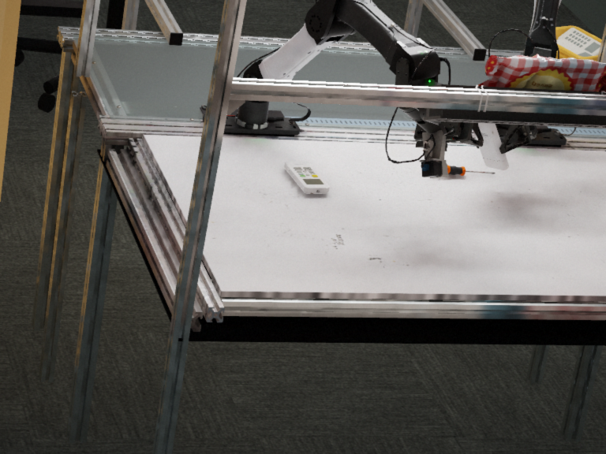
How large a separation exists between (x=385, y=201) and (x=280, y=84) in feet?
2.369

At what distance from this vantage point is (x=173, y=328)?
3873mm

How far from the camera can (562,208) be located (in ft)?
14.725

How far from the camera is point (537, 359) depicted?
5.390 metres

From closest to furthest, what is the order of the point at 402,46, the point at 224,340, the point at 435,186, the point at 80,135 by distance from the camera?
the point at 224,340, the point at 402,46, the point at 435,186, the point at 80,135

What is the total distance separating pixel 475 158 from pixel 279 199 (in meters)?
0.554

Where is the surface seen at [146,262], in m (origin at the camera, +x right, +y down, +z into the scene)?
(-0.296, 0.068, 4.145)

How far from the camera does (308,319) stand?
4.031 m

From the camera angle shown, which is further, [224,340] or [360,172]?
[360,172]

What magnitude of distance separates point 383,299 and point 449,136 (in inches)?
16.31

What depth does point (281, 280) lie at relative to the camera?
3.980 m

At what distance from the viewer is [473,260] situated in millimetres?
4188

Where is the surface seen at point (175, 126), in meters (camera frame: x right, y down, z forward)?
(-0.267, -0.211, 4.587)

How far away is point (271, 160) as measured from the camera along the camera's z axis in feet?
14.721

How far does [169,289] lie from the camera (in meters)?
3.981

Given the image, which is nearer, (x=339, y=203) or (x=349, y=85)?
(x=349, y=85)

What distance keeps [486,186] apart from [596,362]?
757 mm
